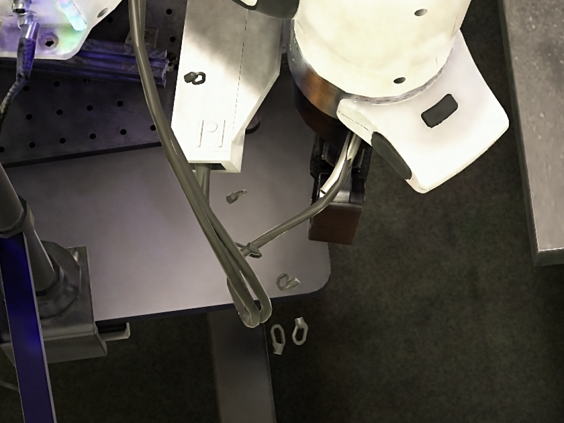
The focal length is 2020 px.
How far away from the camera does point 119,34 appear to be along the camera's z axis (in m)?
1.70

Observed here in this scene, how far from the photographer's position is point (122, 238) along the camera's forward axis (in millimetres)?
1657

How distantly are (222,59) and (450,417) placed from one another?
4.653 feet

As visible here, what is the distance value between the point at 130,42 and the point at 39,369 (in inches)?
13.81

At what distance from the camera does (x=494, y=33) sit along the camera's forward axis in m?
2.63

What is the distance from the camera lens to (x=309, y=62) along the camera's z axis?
3.511 ft

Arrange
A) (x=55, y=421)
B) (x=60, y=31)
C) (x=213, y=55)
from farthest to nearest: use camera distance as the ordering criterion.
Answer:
1. (x=60, y=31)
2. (x=55, y=421)
3. (x=213, y=55)

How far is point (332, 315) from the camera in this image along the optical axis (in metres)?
2.52

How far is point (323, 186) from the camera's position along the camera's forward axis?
3.658 ft

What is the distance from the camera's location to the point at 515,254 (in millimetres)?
2535

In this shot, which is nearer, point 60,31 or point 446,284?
point 60,31

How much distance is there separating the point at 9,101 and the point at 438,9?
71.1cm

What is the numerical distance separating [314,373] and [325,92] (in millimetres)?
1434

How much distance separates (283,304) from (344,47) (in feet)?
4.99

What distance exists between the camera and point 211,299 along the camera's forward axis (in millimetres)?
1639

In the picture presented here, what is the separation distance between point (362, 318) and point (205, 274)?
2.919 ft

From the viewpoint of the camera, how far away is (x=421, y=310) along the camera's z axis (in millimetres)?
2517

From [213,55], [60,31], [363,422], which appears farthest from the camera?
[363,422]

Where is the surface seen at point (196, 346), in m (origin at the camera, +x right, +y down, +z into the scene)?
(-0.107, 0.168, 2.513)

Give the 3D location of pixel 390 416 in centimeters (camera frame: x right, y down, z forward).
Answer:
(13.3, 25.2, 247.6)

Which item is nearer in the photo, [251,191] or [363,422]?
[251,191]

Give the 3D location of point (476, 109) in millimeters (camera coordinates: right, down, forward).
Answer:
(105, -55, 1092)

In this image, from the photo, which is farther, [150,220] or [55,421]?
[150,220]
